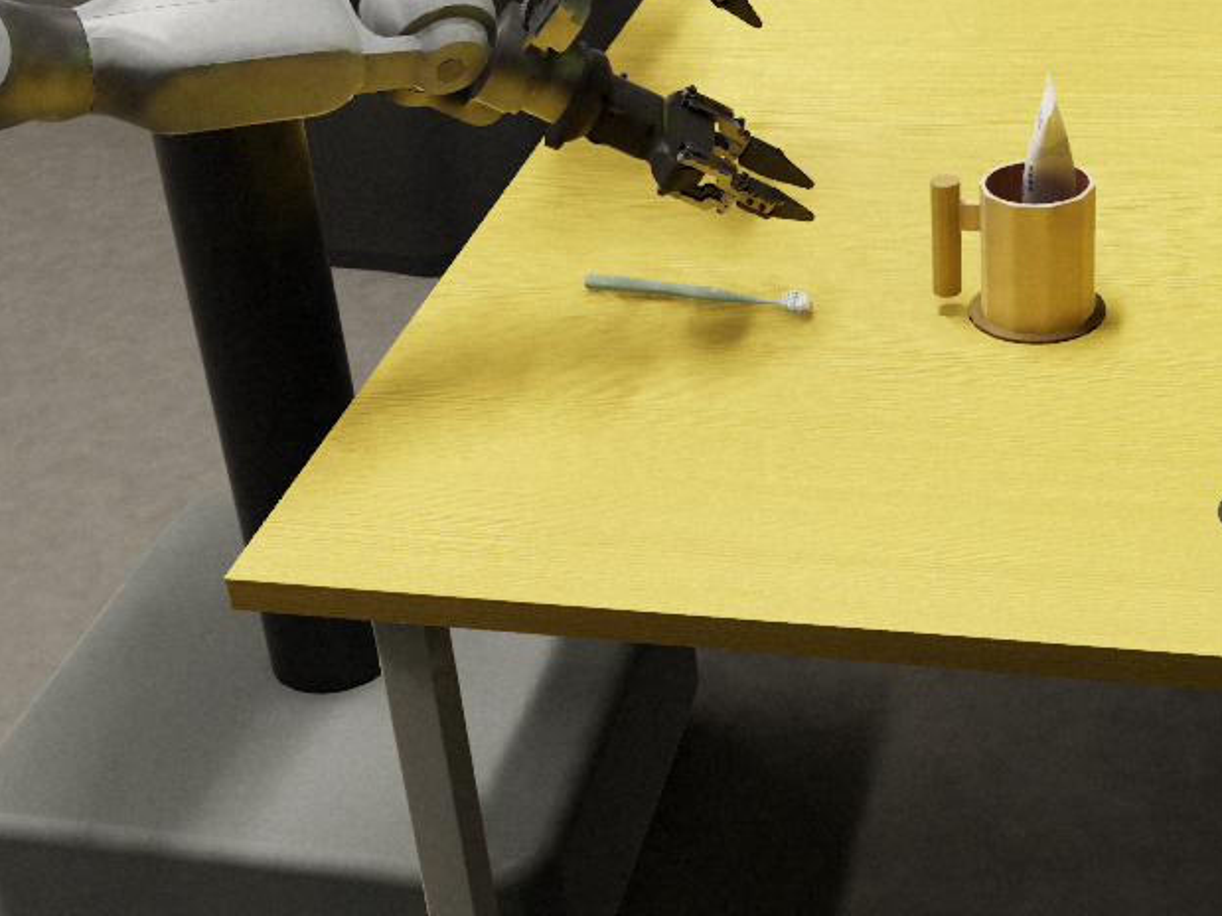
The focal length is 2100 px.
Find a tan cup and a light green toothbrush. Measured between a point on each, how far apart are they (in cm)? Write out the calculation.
Tan cup: pixel (1021, 251), depth ≈ 150.0 cm
Light green toothbrush: pixel (616, 285), depth ≈ 164.8 cm
Offset in the image plane ≈ 29.0 cm
Depth offset = 164.8 - 150.0 = 14.8 cm
Total distance = √(offset in the image plane² + depth offset²) = √(29.0² + 14.8²) = 32.6 cm
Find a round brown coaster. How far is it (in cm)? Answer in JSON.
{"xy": [1086, 326], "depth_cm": 153.2}
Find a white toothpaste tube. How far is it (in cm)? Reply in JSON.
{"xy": [1045, 149], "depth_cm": 148.3}
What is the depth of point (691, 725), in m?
2.338
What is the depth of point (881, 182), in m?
1.788
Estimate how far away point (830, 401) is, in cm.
148.1
